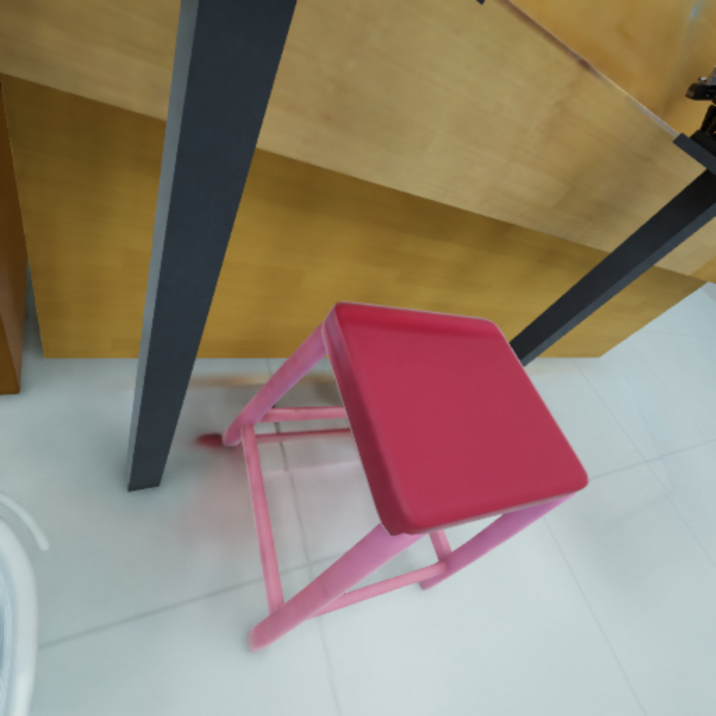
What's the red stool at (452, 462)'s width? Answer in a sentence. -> Edge to edge, the red stool at (452, 462) spans 420 millimeters.
